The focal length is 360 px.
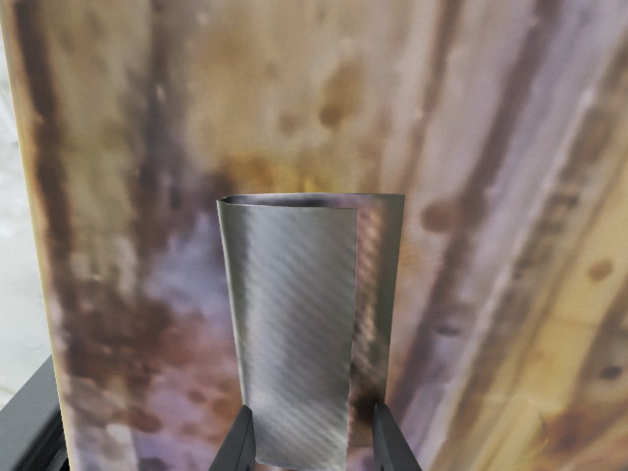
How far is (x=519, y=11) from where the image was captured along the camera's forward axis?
0.385 ft

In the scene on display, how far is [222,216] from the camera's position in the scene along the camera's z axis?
8.0 centimetres

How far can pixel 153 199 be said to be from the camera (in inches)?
5.63

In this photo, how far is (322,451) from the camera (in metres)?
0.11

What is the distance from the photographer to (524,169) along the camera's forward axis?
14.0 cm

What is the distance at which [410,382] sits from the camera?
0.19m

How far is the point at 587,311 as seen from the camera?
0.557 feet

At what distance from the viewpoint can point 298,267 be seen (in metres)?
0.08

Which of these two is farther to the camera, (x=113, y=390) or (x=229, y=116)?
(x=113, y=390)

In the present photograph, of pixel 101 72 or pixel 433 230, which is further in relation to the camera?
pixel 433 230

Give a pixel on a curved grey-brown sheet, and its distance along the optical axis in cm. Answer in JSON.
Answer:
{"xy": [341, 308], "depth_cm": 8.5}

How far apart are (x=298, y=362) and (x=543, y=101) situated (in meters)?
0.12

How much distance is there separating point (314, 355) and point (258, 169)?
7.7 centimetres

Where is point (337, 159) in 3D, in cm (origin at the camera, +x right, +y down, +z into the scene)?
(0.9, -2.9, 13.7)

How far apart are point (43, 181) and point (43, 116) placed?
0.083 ft

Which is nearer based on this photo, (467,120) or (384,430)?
(384,430)

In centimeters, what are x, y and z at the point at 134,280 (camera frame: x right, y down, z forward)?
(-8.0, 2.0, 15.9)

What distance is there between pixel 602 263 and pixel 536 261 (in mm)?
30
